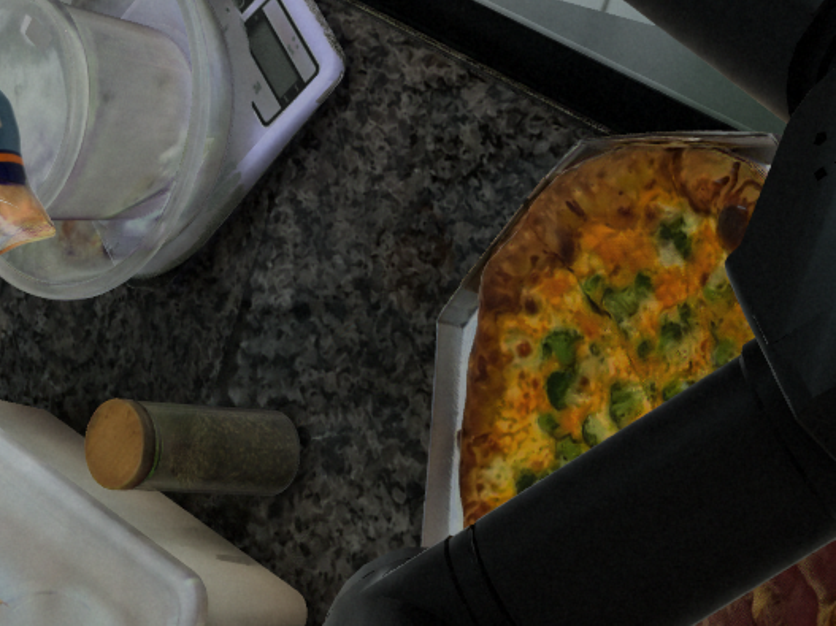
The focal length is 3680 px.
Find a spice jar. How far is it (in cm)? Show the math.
Position in the image: (119, 458)
Edge pixels: (119, 399), (119, 489)
Apparent span = 489 - 399 = 90 px
Physical span ~ 5.3 cm
Depth = focal length * physical span / apparent span = 3680 * 5.3 / 90 = 216.7 cm
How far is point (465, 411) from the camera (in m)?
2.103
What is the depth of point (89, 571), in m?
2.193
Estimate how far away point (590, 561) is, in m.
1.320
